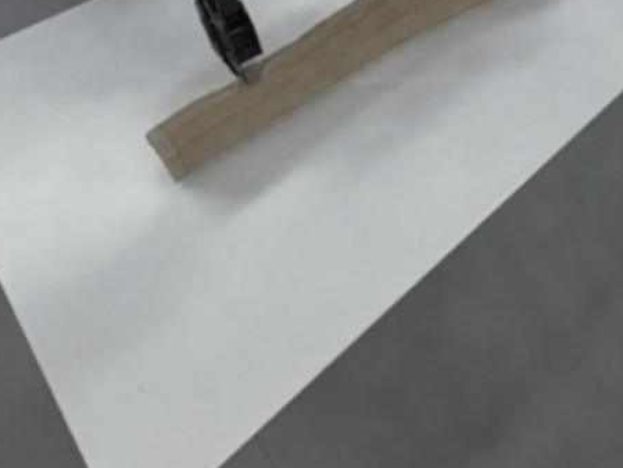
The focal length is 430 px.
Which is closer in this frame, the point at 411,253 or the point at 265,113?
the point at 265,113

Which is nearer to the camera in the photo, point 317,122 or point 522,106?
point 317,122

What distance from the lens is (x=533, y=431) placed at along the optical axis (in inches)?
53.45

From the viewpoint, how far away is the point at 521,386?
1.372 m

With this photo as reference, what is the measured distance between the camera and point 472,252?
1417mm

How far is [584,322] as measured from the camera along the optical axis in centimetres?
142.3

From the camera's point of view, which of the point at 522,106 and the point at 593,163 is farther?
the point at 593,163

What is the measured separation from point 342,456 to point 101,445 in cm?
89.9

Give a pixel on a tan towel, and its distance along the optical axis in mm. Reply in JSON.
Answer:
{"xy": [300, 75], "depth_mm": 494}

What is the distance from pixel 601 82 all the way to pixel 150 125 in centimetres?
69.0

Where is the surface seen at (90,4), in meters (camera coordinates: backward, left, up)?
(-0.573, 0.331, 0.351)

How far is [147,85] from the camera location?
562mm

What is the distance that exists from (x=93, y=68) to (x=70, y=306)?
1.004 ft

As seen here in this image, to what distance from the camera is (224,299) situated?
1.746 feet

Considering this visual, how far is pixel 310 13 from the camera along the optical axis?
0.607 meters

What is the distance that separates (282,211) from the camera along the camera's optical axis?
554mm

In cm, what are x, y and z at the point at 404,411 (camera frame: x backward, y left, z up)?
(-132.6, -25.0, -41.5)

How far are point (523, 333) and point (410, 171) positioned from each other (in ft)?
3.321
